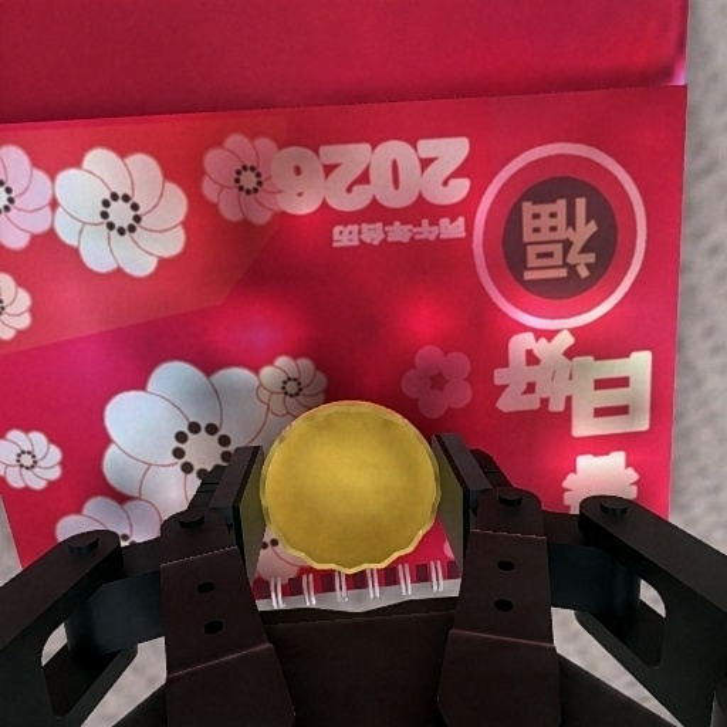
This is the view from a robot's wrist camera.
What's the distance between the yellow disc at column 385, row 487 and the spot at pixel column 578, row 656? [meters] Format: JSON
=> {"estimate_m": 0.118}
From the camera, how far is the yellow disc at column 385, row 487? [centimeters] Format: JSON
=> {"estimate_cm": 16.0}
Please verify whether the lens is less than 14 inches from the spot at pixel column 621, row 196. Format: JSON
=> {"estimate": true}
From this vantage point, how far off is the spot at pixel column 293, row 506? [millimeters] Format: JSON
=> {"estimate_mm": 156}
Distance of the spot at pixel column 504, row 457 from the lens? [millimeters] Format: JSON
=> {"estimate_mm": 174}
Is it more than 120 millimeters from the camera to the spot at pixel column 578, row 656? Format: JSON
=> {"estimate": true}
